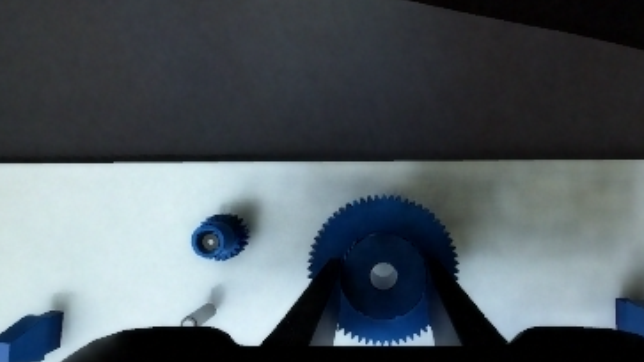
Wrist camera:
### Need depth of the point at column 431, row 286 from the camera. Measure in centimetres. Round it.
Approximately 11 centimetres.

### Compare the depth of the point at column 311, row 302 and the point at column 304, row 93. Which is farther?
The point at column 304, row 93, it's more distant.

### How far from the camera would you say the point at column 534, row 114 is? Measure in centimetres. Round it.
16 centimetres or so.

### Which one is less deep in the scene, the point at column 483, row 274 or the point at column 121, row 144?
The closer one is the point at column 483, row 274.

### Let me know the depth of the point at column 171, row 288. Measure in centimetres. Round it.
About 19 centimetres.

